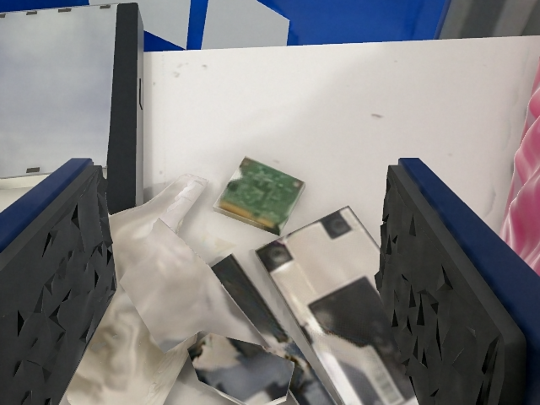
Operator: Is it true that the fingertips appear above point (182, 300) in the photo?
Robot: yes
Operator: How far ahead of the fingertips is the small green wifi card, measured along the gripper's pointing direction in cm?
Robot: 10.5 centimeters
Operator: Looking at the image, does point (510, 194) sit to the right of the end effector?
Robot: yes
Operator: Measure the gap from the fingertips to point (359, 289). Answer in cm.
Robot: 10.1 centimeters
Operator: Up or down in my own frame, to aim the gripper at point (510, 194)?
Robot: down
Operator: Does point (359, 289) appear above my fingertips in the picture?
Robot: no
